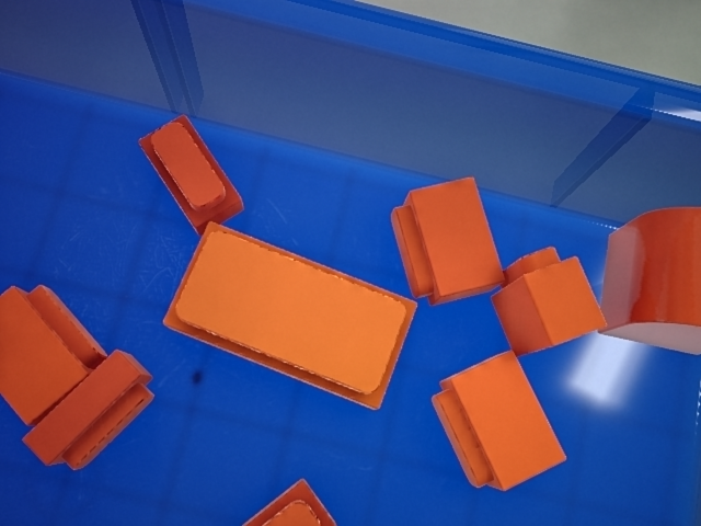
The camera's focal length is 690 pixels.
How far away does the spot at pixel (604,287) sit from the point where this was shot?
Roughly 0.205m
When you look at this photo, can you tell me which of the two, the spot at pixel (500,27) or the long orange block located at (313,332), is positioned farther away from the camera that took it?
The spot at pixel (500,27)
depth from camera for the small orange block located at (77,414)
Roughly 0.173m
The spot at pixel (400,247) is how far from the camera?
Roughly 0.199m
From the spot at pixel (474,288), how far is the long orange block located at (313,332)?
Roughly 0.046m
